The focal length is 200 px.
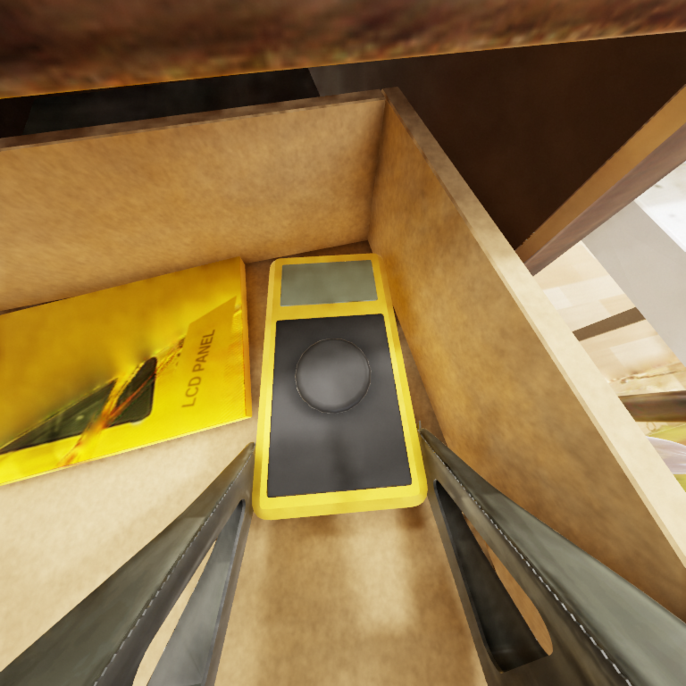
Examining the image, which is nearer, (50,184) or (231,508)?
(231,508)

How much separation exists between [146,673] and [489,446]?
16.8 cm

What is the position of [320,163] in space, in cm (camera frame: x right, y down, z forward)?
(-1.2, -9.7, 11.1)

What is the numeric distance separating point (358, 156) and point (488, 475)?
0.168 m

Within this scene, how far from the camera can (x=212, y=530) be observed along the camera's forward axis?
0.056 metres

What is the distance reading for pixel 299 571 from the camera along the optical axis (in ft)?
0.311

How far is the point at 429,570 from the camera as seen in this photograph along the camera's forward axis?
3.73 inches

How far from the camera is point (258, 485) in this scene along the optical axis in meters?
0.079

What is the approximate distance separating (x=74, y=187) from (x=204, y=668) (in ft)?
0.616

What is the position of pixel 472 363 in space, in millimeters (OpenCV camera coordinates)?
(49, 8, 78)

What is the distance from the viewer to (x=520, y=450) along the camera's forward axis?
65 millimetres

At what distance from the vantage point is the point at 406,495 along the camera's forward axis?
0.076 m

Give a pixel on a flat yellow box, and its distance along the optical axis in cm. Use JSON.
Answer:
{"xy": [154, 329], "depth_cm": 13.0}

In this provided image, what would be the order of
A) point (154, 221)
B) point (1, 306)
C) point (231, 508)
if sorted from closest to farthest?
point (231, 508) < point (154, 221) < point (1, 306)

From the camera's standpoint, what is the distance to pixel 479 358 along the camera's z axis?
7.4 cm

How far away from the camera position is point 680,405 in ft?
1.876

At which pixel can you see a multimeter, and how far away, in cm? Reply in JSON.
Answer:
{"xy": [303, 465], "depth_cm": 8.0}

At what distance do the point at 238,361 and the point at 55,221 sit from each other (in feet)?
0.375
